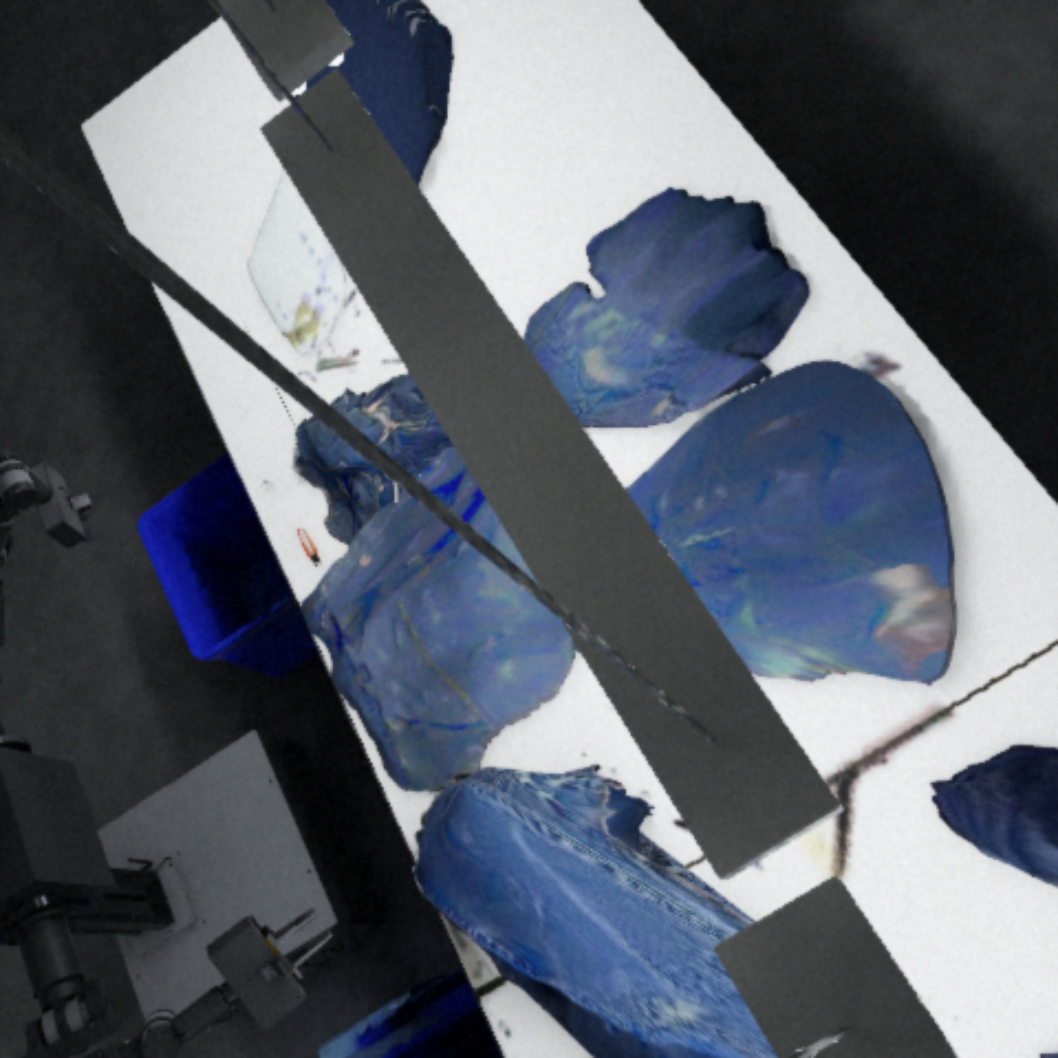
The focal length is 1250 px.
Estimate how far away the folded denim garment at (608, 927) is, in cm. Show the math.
True size ~ 23.4 cm
Opposite edges: (568, 996), (641, 871)
Size in the image = sqrt((641 - 568)**2 + (996 - 871)**2) = 145 px
Distance = focal length * true size / size in the image = 1250 * 23.4 / 145 = 201.7 cm
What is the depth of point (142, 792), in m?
3.656
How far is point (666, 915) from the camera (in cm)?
203.7
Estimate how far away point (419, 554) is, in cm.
253.3
